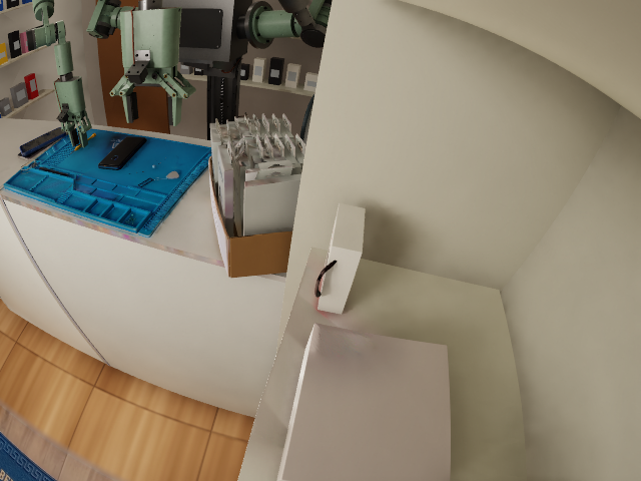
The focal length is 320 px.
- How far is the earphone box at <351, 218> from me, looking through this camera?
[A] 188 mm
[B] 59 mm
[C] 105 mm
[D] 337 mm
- D
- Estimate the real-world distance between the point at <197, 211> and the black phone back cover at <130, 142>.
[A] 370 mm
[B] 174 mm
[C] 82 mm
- A
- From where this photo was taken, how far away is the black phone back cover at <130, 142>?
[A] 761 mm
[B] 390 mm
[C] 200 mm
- A
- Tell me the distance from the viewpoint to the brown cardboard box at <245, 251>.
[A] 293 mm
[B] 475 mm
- B
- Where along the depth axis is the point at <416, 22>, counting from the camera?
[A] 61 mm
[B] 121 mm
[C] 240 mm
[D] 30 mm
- C
